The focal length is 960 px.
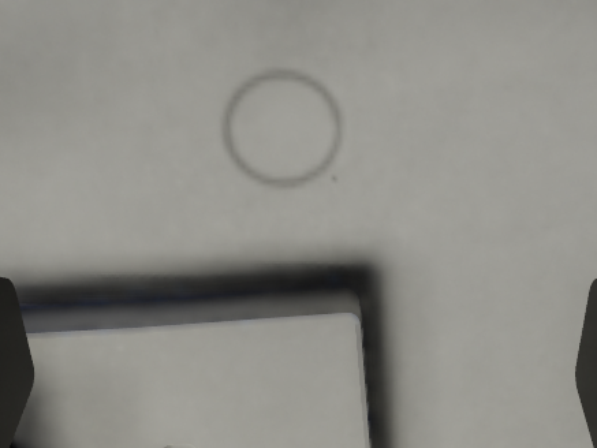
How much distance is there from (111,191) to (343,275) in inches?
1.31

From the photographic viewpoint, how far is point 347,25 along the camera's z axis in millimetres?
120

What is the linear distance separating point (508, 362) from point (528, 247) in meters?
0.02

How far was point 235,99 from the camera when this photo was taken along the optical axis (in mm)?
124

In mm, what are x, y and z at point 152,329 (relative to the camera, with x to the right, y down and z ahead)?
(-19, 14, 125)

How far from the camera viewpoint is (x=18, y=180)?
0.13 m

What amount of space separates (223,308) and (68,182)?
0.03 m

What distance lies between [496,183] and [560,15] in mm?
23

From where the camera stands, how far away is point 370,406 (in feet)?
0.45

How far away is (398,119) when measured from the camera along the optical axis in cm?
12.4

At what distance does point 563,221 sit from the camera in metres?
0.13

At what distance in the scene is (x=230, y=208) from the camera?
5.07 inches

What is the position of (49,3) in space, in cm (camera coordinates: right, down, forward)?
(-3.1, -2.8, 12.0)

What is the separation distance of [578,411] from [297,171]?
0.178ft

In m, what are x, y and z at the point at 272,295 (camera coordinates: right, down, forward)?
(-0.004, 0.010, 0.131)

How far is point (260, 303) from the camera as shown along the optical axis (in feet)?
0.42

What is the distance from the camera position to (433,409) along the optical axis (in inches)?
5.43
